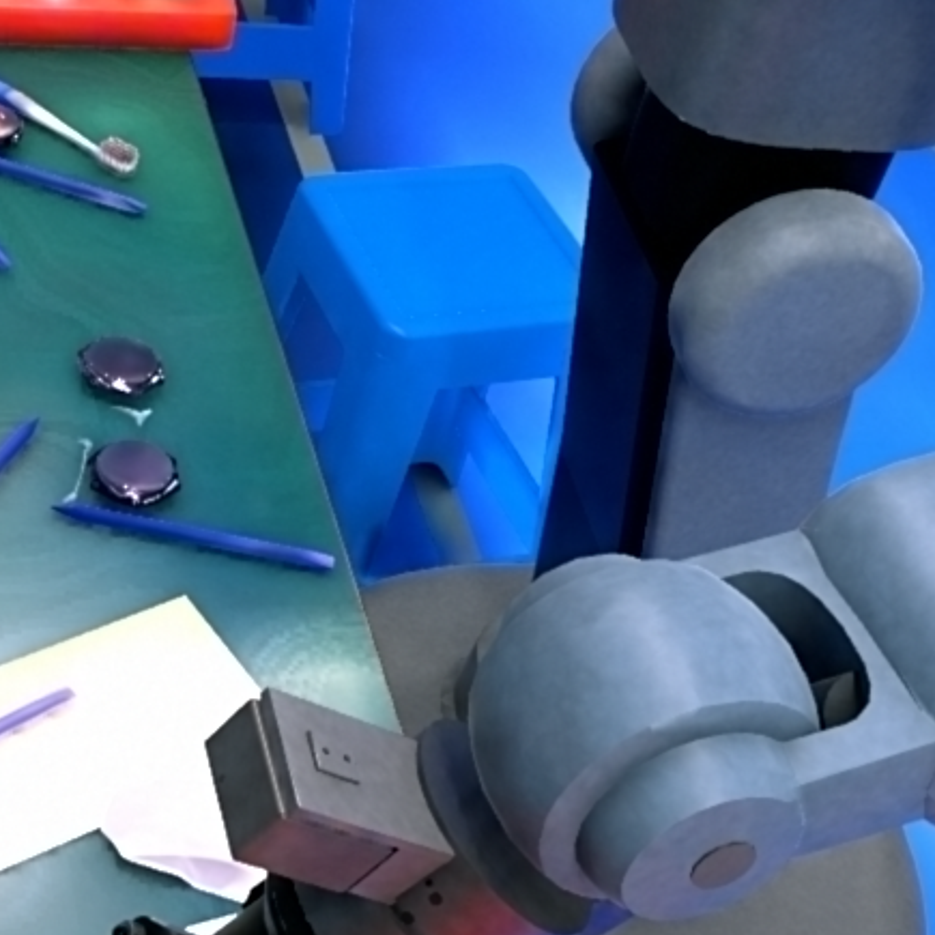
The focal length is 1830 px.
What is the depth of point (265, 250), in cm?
246.9
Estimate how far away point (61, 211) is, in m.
1.16
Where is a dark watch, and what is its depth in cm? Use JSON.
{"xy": [114, 362], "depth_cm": 104.5}
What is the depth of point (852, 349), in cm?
106.3
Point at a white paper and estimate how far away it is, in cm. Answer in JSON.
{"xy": [48, 774], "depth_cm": 85.1}
